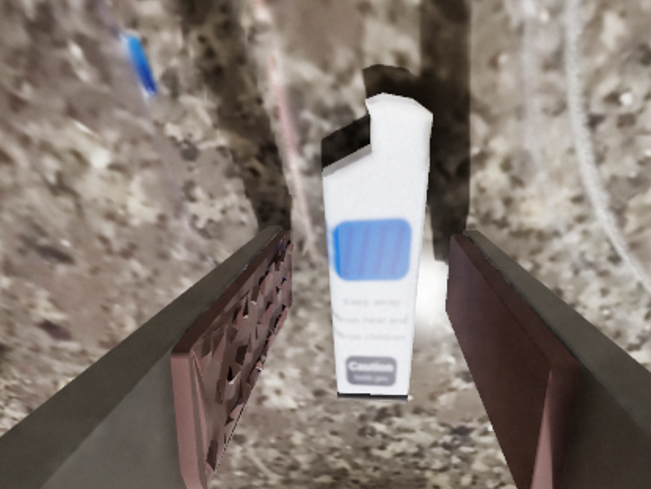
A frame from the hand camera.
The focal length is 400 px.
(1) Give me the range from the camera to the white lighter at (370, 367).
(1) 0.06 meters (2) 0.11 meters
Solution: 2
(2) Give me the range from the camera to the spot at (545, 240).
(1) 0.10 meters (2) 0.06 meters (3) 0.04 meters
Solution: 1
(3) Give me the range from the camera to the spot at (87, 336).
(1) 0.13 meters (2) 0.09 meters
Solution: 1
